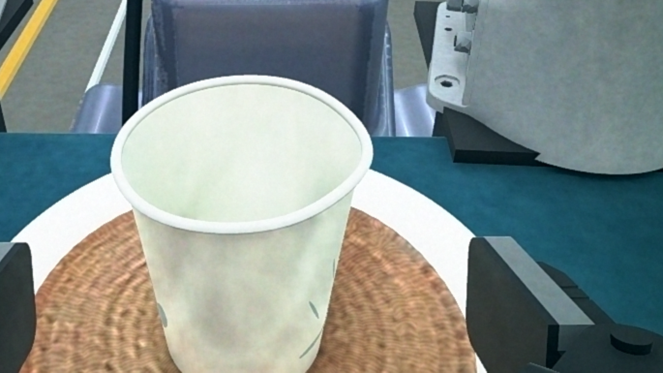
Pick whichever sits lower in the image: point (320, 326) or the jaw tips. Point (320, 326).
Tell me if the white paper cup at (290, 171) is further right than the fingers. Yes.
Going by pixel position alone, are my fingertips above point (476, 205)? No.
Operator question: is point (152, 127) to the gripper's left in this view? Yes.
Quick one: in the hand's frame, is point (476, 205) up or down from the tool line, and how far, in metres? Down 0.073 metres.
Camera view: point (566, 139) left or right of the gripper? Right.
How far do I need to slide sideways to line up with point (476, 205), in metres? Right 0.130 metres.
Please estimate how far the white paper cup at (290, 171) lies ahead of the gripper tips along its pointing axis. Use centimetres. 10.1 centimetres.
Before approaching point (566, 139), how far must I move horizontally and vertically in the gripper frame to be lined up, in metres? Right 0.187 metres; down 0.040 metres.
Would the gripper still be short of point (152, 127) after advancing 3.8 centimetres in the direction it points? Yes.
